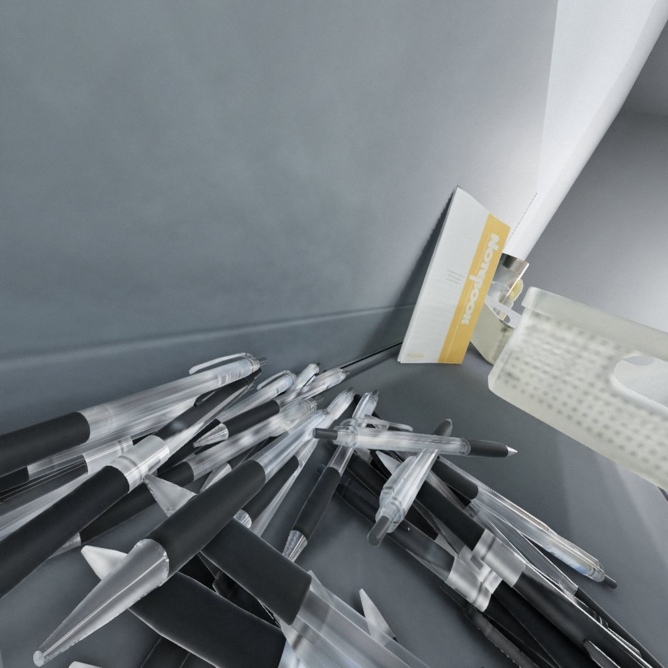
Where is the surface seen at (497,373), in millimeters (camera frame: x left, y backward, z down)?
(-114, -193, 27)

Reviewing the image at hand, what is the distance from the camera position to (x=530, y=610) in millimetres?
99

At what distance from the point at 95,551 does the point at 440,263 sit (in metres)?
0.328

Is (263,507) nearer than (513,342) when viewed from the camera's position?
Yes

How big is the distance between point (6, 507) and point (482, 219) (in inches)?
16.40

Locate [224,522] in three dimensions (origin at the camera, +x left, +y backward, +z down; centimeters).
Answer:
(2.4, -6.0, 4.1)

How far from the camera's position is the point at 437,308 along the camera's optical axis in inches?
13.20

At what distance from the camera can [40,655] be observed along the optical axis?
32 millimetres

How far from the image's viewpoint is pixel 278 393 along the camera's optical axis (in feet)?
0.615

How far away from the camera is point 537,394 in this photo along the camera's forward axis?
17.7 centimetres

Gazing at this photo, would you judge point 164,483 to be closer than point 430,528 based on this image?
Yes

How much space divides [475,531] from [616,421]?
0.379 ft

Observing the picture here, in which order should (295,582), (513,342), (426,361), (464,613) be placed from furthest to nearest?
(426,361), (513,342), (464,613), (295,582)

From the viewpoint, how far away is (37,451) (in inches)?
2.59

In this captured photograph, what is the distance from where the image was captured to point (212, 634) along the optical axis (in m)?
0.062

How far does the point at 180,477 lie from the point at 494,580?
0.421 ft

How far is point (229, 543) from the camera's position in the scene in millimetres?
64
